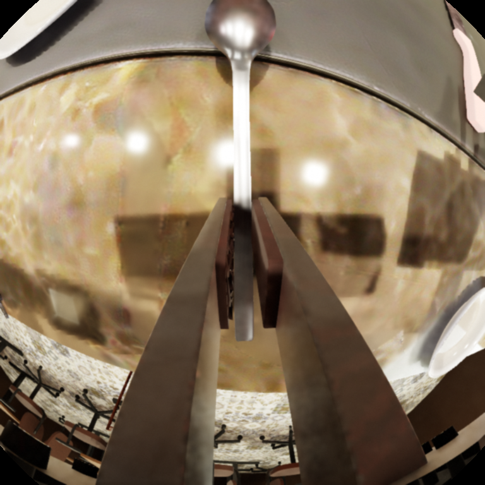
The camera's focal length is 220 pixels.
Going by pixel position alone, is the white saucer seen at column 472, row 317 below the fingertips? yes
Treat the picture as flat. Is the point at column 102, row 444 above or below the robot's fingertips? below
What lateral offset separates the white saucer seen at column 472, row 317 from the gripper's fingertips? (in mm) right by 306
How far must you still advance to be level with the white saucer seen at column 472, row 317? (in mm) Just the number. 7
